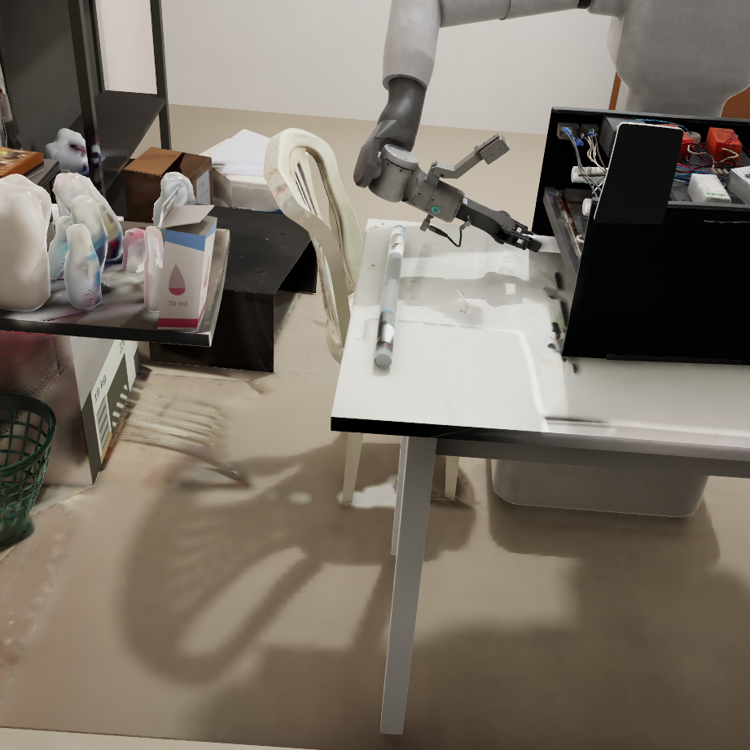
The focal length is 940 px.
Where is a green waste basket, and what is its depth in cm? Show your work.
Pixel: (8, 508)
Endpoints: (25, 395), (25, 527)
Span in the image = 527 - 395 = 132 px
Physical span ≈ 28.4 cm
Depth = focal length * physical span / span in the image = 940 * 28.4 / 132 = 202.2 cm
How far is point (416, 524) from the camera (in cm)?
139.4
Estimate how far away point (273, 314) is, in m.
2.450
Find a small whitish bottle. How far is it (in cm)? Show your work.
Pixel: (87, 267)
Endpoints: (78, 224), (84, 308)
Span in the image = sqrt((84 - 78)^2 + (308 - 224)^2) = 84 px
Physical span ≈ 11.0 cm
Depth = focal length * physical span / span in the image = 940 * 11.0 / 84 = 123.1 cm
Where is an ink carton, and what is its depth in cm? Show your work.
Pixel: (193, 256)
Endpoints: (171, 329), (189, 205)
Span in the image = sqrt((189 - 171)^2 + (329 - 205)^2) = 125 px
Physical span ≈ 15.8 cm
Depth = focal length * physical span / span in the image = 940 * 15.8 / 125 = 118.8 cm
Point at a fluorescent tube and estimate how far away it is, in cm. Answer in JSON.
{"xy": [388, 315], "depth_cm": 141.3}
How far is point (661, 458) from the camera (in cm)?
131.3
